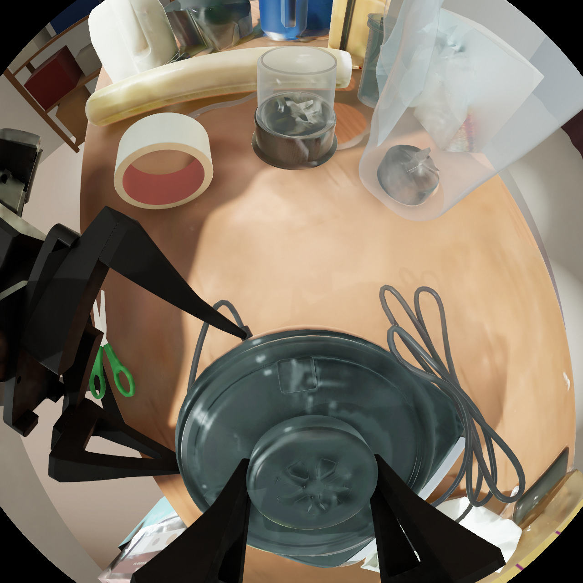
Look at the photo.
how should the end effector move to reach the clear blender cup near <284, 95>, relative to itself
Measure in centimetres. 1.5 centimeters to the left / 20.8 centimeters up / 14.4 centimeters forward
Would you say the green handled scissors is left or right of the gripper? left
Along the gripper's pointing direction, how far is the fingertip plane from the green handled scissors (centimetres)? 10.3 centimeters
